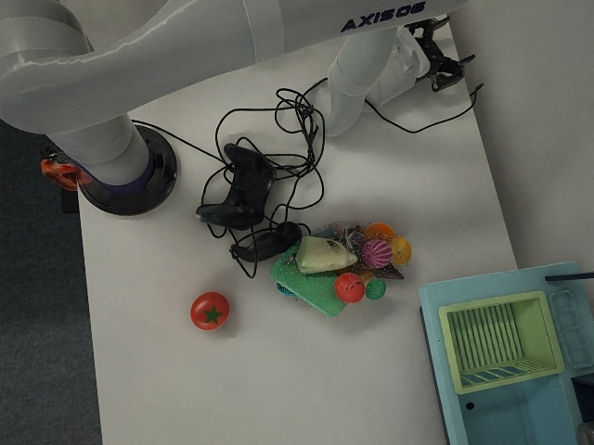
the depth at the red toy tomato at pixel (x=217, y=308)? Tell me briefly.
Close to 59.2 cm.
So how far away from us is the spot at pixel (x=81, y=69) in this picture? Tell me briefly.
Its depth is about 32.1 cm.
The toy dish rack at pixel (x=522, y=310) — depth? Tell me briefly.
Estimated at 64.4 cm.
